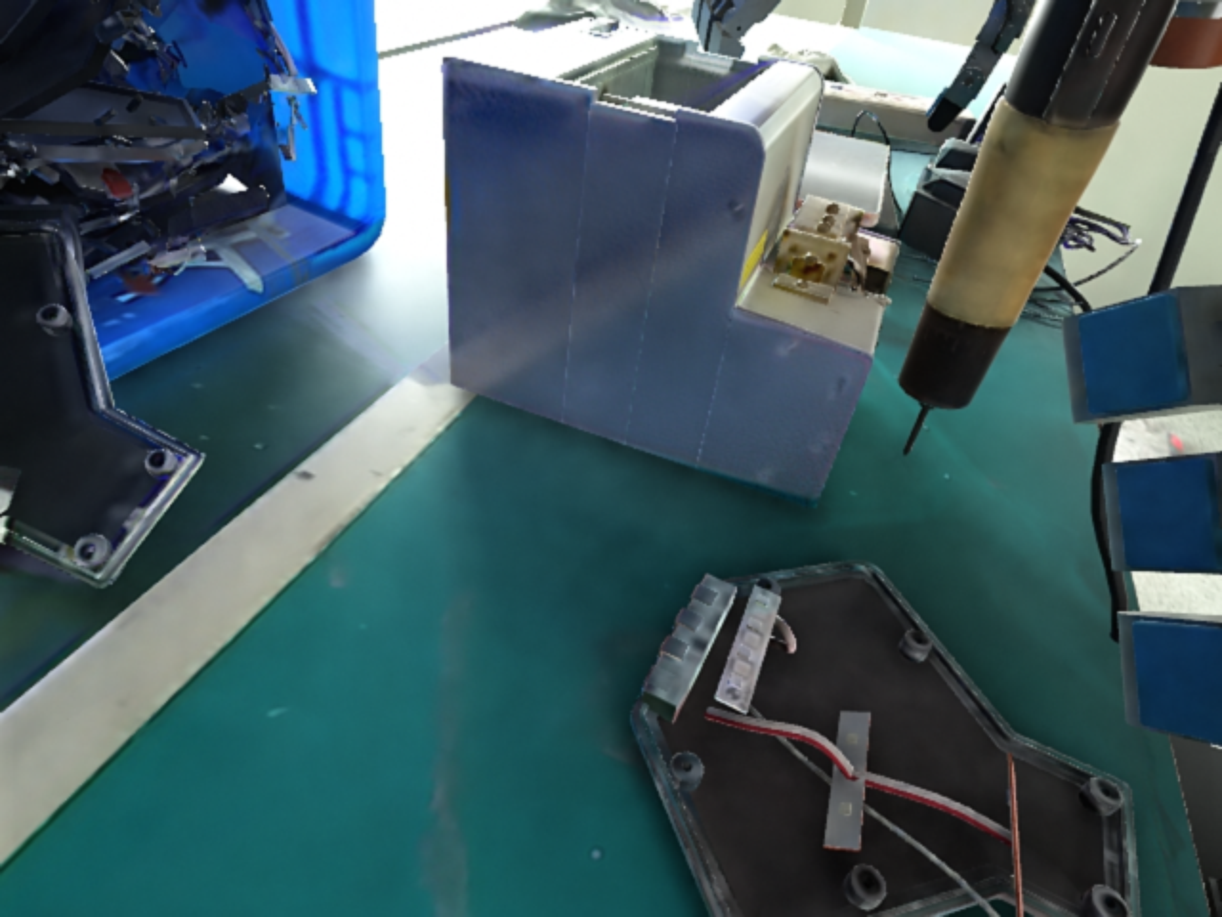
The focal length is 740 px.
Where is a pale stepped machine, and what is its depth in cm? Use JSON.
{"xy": [695, 323], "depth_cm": 29.3}
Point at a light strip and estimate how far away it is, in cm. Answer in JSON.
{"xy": [846, 822], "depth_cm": 20.3}
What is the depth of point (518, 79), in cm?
26.5
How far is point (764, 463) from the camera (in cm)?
31.8
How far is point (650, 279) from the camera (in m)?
0.289
